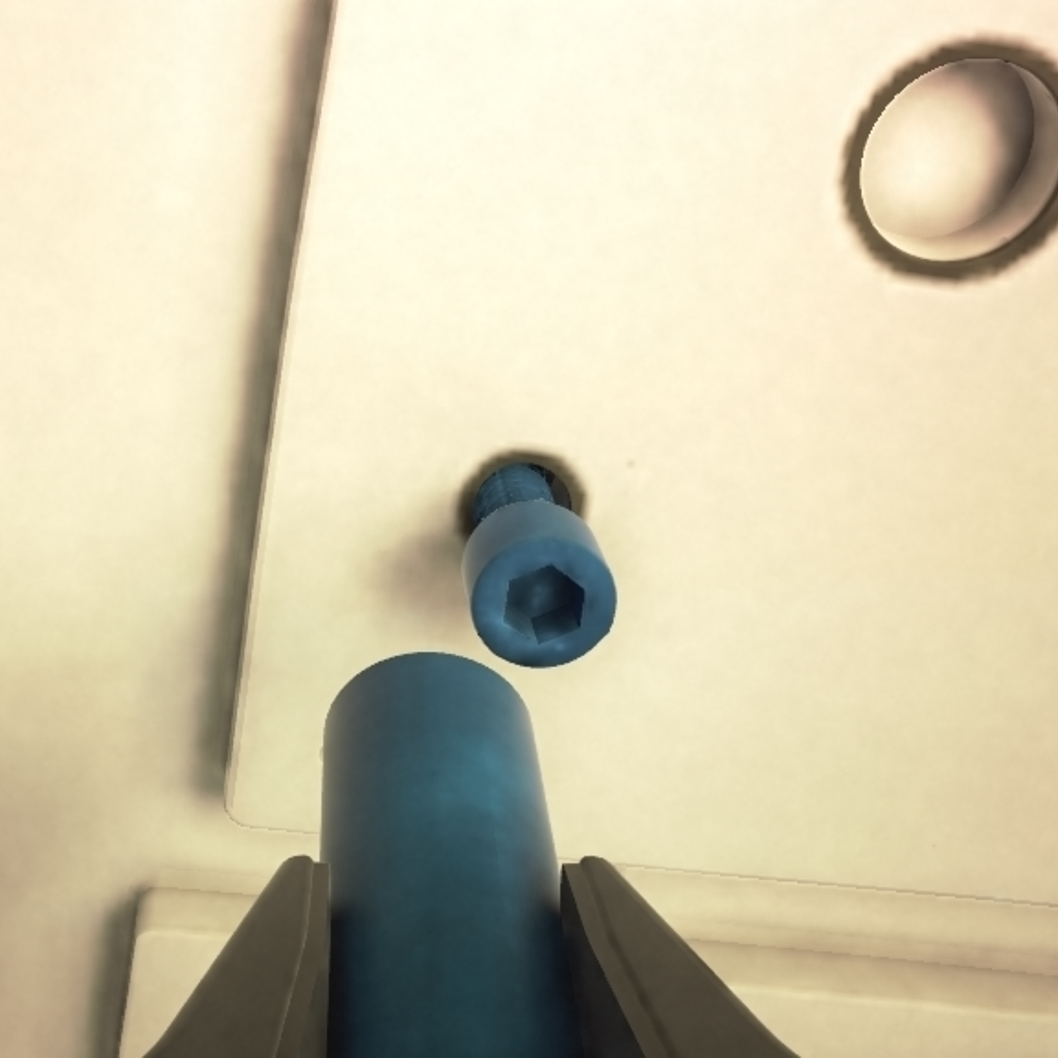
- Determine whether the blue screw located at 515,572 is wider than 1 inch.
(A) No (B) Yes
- (A) No
